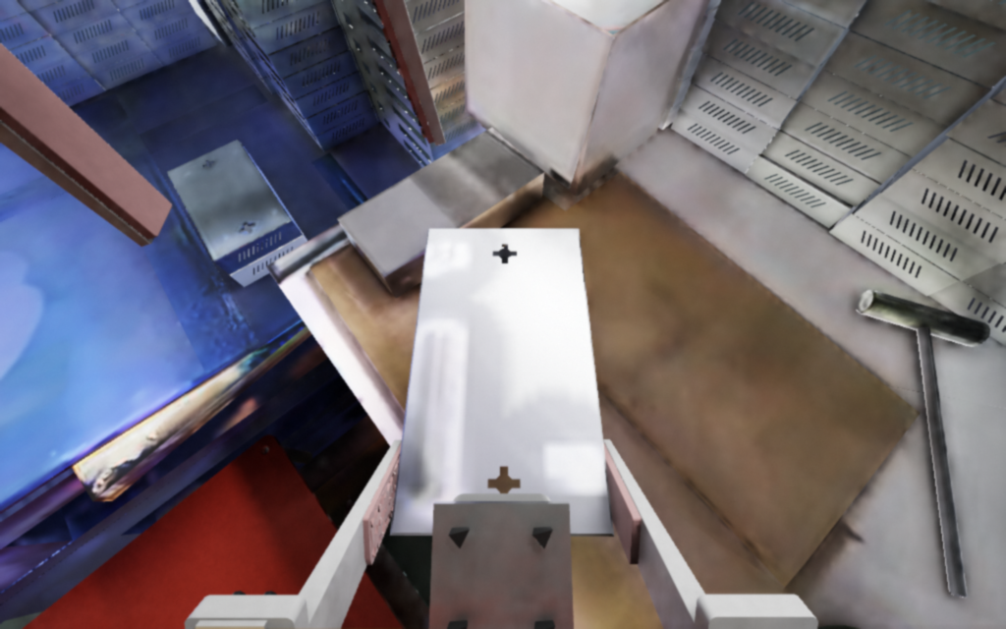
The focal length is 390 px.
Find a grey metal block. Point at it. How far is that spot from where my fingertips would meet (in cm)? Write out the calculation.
Where the fingertips would meet: at (502, 460), depth: about 19.4 cm
Grey metal block: at (406, 212), depth: about 33.5 cm
Forward = object depth - fingertip depth = 33.5 - 19.4 = 14.1 cm
Right of the fingertips: about -8.2 cm
Down from the fingertips: about -15.8 cm
Straight-line distance = sqrt(forward^2 + right^2 + down^2) = sqrt(14.1^2 + (-8.2)^2 + (-15.8)^2) = 22.7 cm
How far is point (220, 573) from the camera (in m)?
0.52
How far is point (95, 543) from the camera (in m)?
0.53
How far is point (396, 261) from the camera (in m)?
0.32
